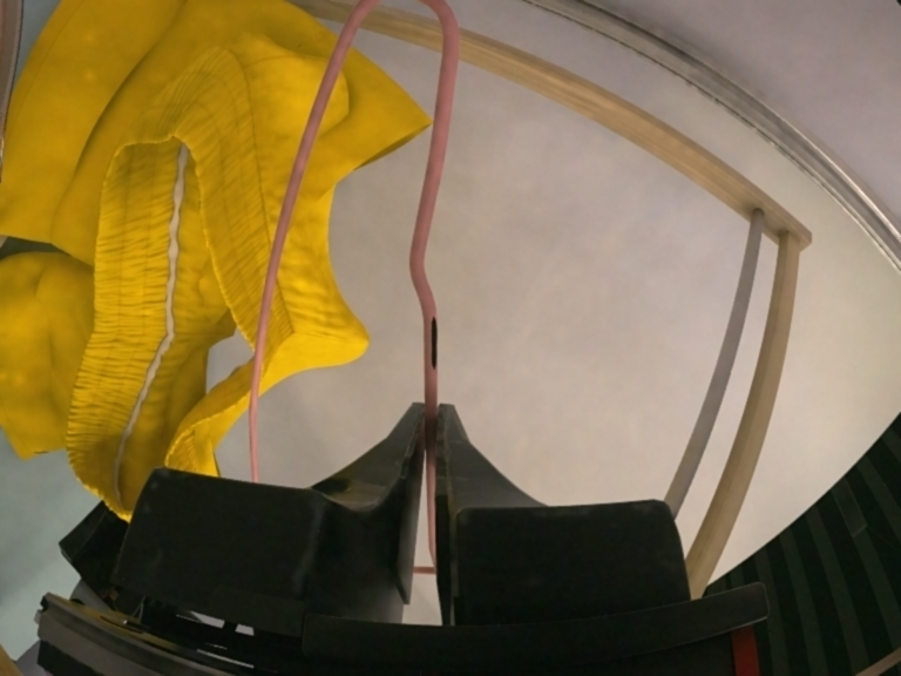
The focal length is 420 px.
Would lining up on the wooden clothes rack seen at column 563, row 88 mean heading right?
yep
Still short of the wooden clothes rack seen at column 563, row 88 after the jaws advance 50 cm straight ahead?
nope
